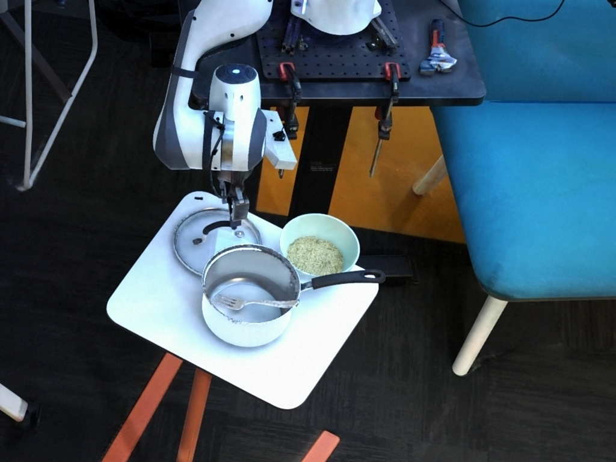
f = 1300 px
Distance from camera to the fork seen at (237, 306): does it exceed 4 m?
[A] Yes [B] No

[B] No

Report the depth value at the light blue bowl seen at (339, 232).
[A] 2.45 m [B] 1.33 m [C] 0.40 m [D] 0.73 m

[A] 2.45 m

How much distance separates the camera from the adjustable wrench seen at (436, 49)?
[A] 1.75 m [B] 2.66 m

[B] 2.66 m

